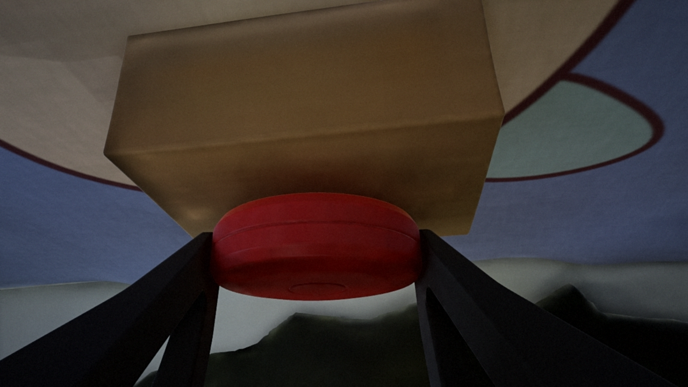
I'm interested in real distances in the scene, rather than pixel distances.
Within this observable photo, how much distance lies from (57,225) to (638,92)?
9.46 inches

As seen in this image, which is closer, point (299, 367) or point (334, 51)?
point (334, 51)

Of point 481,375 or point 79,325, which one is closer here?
point 79,325

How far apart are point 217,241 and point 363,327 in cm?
15.1

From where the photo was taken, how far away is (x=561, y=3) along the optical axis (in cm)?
10.7

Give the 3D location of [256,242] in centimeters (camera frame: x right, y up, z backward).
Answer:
(-1.8, -1.0, -9.0)

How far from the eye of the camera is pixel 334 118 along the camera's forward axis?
0.092 meters

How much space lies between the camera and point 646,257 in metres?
0.233

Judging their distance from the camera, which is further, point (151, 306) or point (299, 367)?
point (299, 367)

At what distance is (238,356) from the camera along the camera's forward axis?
0.247 m

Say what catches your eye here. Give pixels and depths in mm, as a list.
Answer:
- red tape measure (263, 250): 89 mm

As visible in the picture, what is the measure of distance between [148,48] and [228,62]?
0.023m

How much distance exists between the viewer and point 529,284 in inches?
9.54

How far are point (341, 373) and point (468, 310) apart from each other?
0.154 m

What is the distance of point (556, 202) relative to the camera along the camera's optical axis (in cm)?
20.2

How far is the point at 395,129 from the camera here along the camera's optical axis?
91 mm

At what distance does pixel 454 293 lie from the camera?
0.084 meters

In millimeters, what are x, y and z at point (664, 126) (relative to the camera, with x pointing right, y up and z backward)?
(110, 23, -153)
